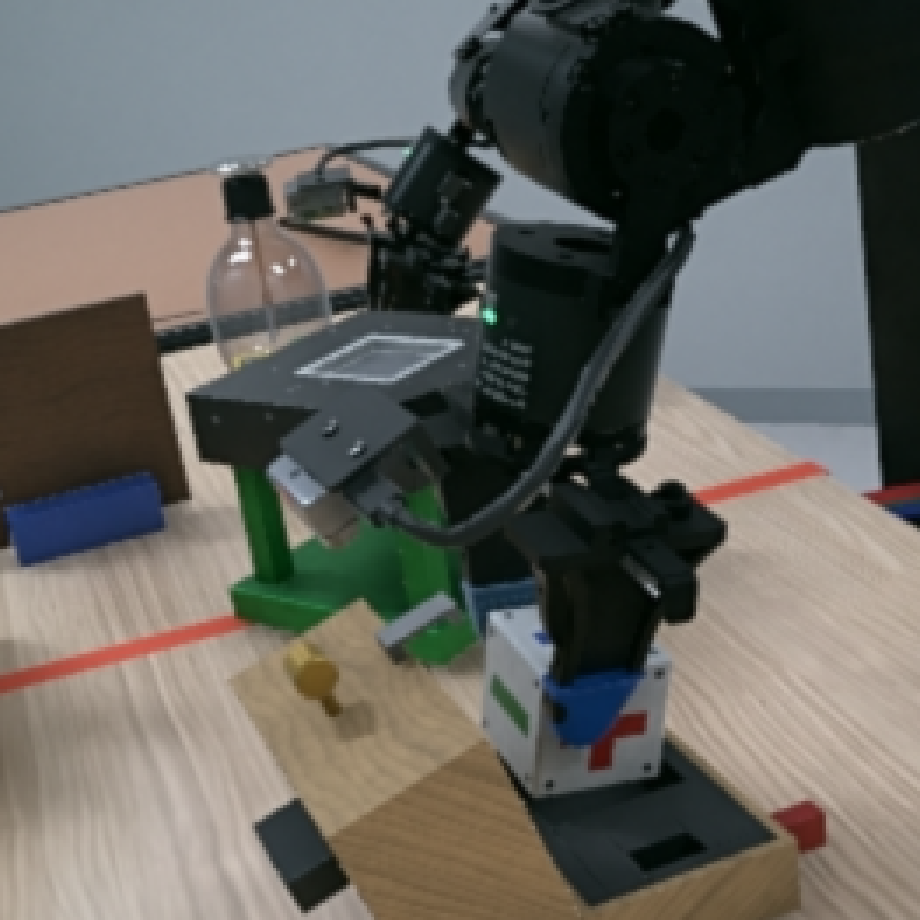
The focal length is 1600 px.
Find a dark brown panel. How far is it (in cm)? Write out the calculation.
Pixel: (29, 393)
Edges: (31, 318), (74, 489)
Apparent size = sqrt((74 - 31)**2 + (489 - 318)**2) = 176 px
True size ~ 9.9 cm
Depth = focal length * true size / apparent size = 1600 * 9.9 / 176 = 90.0 cm
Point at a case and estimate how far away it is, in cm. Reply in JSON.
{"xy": [694, 841], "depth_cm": 51.8}
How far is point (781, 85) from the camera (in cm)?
45.0
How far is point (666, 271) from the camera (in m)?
0.446
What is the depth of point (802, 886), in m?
0.533
